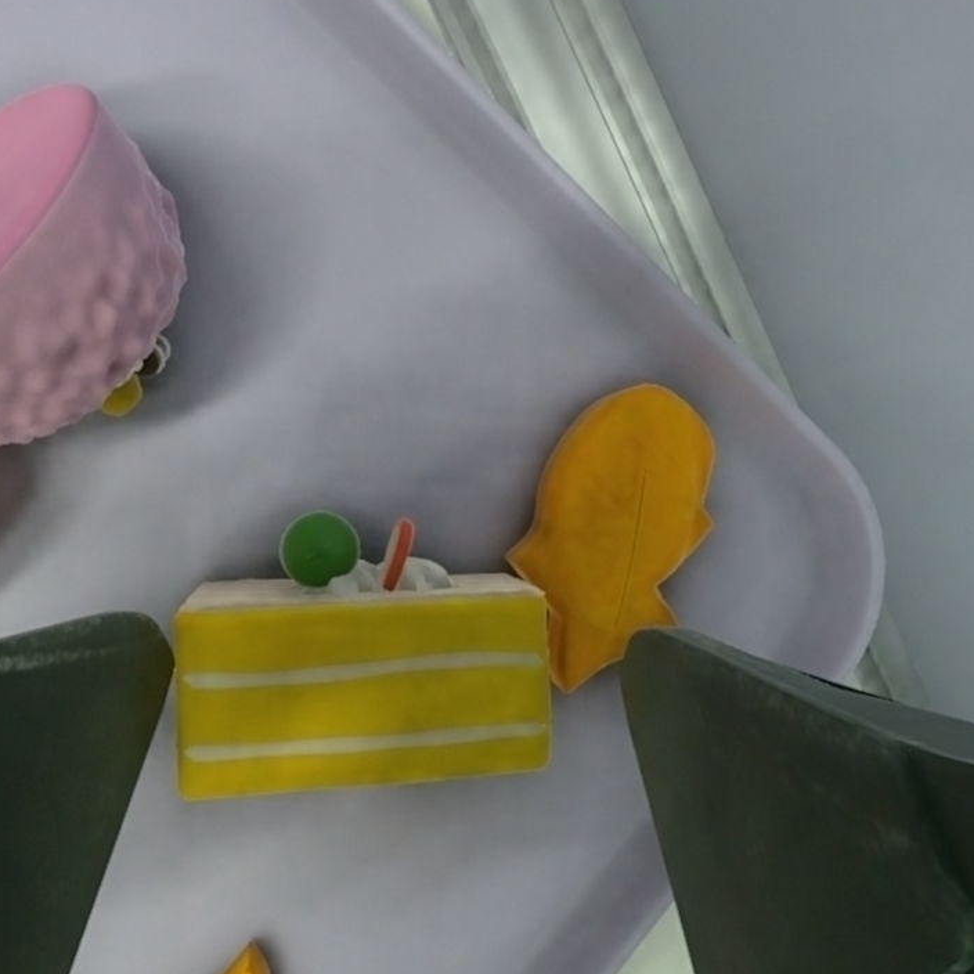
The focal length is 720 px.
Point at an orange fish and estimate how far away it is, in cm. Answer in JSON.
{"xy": [612, 469], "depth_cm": 14.2}
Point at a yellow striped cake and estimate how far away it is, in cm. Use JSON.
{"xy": [252, 714], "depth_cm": 11.9}
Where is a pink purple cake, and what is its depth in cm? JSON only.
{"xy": [35, 289], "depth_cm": 9.0}
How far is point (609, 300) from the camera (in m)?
0.152
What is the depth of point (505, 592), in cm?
12.7
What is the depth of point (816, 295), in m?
0.202
